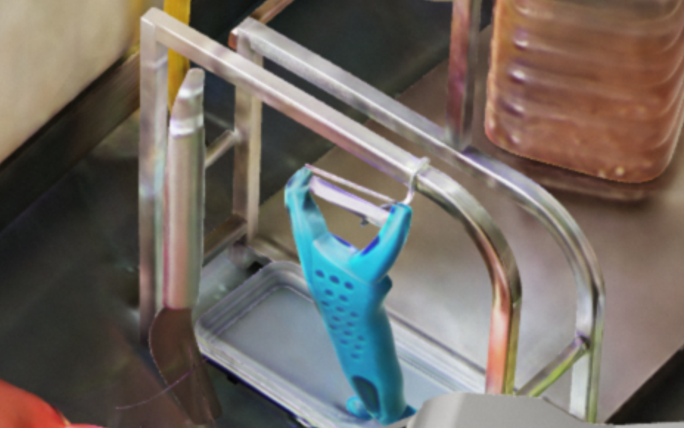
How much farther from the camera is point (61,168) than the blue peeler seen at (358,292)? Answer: Around 0.29 meters.
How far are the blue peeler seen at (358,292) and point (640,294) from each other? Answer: Around 0.27 meters.
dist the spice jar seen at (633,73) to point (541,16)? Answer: Around 0.05 meters.
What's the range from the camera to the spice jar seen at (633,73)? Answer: Around 2.10 meters.
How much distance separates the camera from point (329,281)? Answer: Around 1.88 meters.
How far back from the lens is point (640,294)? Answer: Around 2.10 meters.
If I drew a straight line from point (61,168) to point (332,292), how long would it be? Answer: Around 0.32 meters.
